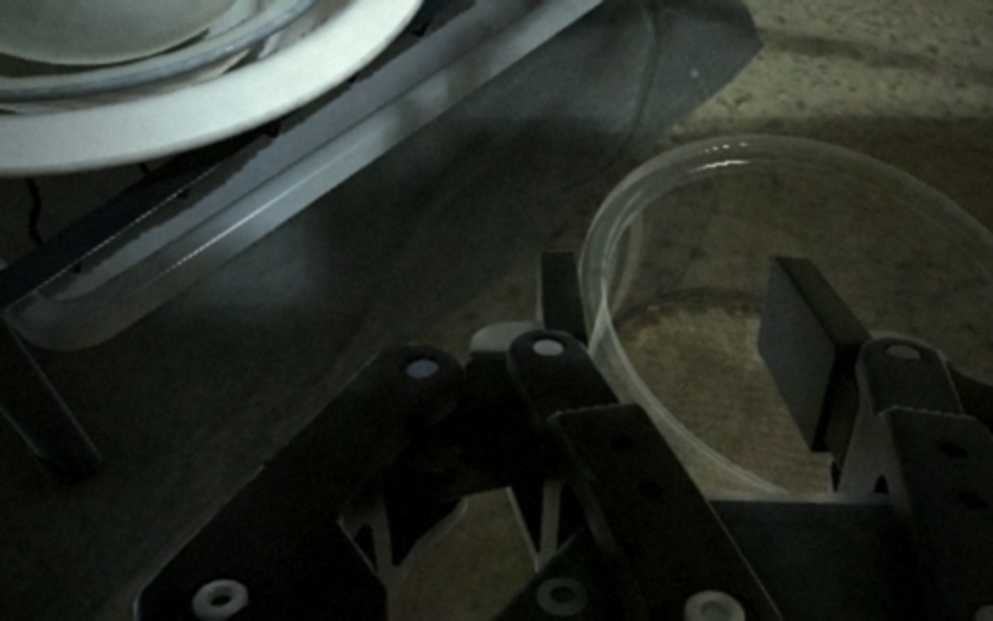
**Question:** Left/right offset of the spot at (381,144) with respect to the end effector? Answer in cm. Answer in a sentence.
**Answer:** The TCP must translate sideways to align with the spot at (381,144), by 7.6 centimetres to the left.

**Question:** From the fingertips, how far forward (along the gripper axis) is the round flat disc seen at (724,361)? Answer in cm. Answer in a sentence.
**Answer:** Measured along the approach axis, the fingertips are short of the round flat disc seen at (724,361) by 10.7 centimetres.

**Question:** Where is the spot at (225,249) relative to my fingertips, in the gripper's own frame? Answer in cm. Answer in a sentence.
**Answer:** You'd move 11.8 centimetres to the left, 2.5 centimetres down and 8.0 centimetres forward.

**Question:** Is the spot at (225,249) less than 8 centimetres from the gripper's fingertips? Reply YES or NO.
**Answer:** NO.

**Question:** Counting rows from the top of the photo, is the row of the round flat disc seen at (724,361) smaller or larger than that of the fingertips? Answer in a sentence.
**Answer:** The row number is larger for the round flat disc seen at (724,361).

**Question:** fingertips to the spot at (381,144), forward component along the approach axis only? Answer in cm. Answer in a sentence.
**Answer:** Ignoring sideways offset, the spot at (381,144) is ahead of the fingertips along the gripper's pointing direction by 12.8 centimetres.

